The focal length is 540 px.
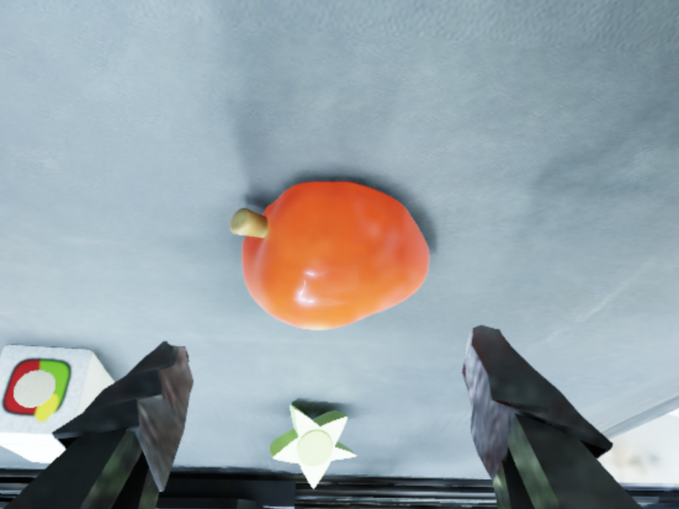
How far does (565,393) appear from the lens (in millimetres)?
287

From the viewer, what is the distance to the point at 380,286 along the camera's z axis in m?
0.14

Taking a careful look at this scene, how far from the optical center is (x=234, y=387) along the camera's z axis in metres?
0.29

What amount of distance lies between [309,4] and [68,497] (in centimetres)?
9.2

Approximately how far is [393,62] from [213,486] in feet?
1.55

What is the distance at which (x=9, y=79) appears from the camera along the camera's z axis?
0.363ft

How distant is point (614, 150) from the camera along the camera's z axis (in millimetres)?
125

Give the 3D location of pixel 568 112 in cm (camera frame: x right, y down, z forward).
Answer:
(4.9, -3.0, 11.5)

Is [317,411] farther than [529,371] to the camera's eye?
Yes

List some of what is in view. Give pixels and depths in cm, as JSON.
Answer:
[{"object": "white sushi slice", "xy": [28, 394], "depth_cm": 22.5}, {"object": "green toy star fruit", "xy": [309, 444], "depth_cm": 29.6}]

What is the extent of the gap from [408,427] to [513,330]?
165 millimetres

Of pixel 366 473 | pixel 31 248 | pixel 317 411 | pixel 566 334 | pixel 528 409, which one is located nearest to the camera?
pixel 528 409

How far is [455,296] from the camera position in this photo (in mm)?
190

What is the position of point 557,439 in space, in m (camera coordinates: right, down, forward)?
(0.039, 0.033, 0.094)

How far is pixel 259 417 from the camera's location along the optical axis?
0.34m

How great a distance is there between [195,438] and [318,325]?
29.2 cm

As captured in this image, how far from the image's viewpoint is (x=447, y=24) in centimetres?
9.7

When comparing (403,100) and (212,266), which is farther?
(212,266)
